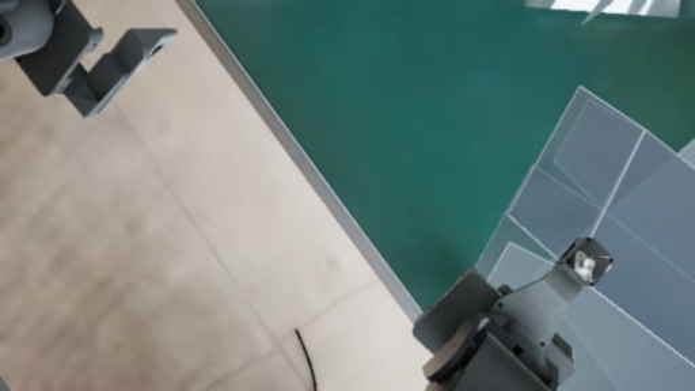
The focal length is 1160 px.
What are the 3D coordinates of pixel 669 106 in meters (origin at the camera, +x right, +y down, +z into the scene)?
(0.301, -0.083, 1.083)

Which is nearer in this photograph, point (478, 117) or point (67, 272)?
point (478, 117)

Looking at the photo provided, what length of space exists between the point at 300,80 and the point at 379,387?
84.9 centimetres

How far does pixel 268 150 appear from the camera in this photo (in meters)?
1.760

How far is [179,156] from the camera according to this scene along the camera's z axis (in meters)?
1.696

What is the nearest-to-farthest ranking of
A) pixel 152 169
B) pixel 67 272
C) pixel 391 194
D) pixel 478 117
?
pixel 391 194 < pixel 478 117 < pixel 67 272 < pixel 152 169

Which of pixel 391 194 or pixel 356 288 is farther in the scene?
pixel 356 288

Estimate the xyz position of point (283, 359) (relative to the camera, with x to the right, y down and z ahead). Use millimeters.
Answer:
(-91, 232, 1642)

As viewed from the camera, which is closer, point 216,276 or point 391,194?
point 391,194

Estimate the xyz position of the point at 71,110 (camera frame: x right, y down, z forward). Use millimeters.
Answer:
(-395, -121, 1655)

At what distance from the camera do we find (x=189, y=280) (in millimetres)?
1630

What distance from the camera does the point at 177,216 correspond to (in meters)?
1.659

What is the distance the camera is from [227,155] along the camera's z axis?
5.671 ft

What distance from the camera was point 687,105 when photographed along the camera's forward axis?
109.3 centimetres

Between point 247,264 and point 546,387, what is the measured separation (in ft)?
3.226

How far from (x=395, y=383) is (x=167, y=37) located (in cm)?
101.7

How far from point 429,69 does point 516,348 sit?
1.004 feet

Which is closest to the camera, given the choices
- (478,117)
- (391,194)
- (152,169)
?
(391,194)

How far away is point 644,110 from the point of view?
1067mm

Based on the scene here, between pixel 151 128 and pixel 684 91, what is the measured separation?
2.793 feet

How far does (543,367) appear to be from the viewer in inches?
29.96

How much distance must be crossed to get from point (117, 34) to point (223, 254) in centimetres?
37.1

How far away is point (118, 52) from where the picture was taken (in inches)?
28.89
